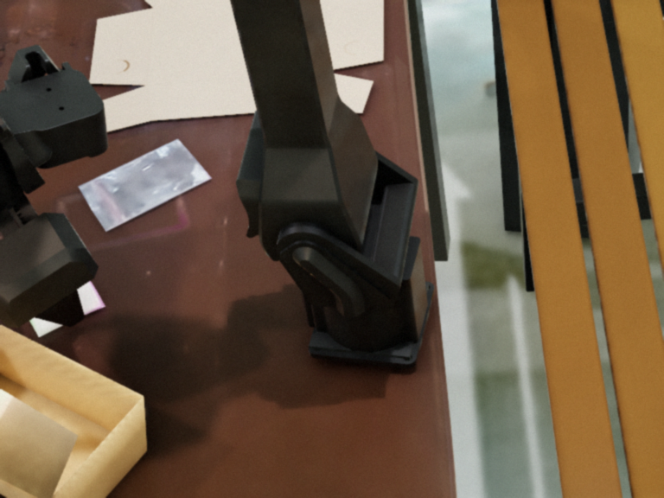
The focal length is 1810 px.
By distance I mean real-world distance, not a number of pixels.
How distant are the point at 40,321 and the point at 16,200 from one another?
0.321 feet

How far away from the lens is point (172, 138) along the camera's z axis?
1.223m

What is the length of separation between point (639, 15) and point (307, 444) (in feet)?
2.505

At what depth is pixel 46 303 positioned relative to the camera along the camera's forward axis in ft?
3.342

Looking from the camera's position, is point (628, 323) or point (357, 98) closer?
point (357, 98)

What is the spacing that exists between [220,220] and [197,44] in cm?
17.4

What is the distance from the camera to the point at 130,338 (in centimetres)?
110.5

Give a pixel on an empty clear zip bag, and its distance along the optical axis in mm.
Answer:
(128,196), 1186 mm

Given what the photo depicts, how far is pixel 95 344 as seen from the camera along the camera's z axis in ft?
3.625

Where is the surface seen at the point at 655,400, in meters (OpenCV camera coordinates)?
(0.243, 0.114, 1.363)

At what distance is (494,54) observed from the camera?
6.198 feet

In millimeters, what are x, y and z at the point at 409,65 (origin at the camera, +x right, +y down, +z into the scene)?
(53, -126, 1246)

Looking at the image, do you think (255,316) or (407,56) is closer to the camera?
(255,316)

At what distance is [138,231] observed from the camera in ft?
3.828

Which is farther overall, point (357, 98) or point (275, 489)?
point (357, 98)

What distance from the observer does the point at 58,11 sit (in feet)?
4.362

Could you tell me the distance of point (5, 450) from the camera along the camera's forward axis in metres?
0.916

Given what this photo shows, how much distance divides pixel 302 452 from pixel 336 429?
0.025 m
